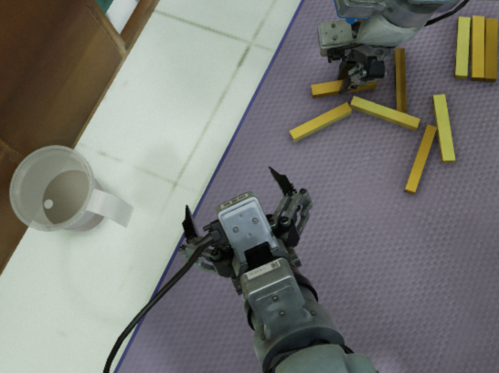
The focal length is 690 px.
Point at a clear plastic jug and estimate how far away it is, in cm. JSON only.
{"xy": [109, 203], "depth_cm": 94.5}
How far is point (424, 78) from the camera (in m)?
1.05
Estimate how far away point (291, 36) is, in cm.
110.5
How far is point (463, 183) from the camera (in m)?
0.99
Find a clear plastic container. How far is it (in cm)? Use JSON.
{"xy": [43, 176], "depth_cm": 96.9}
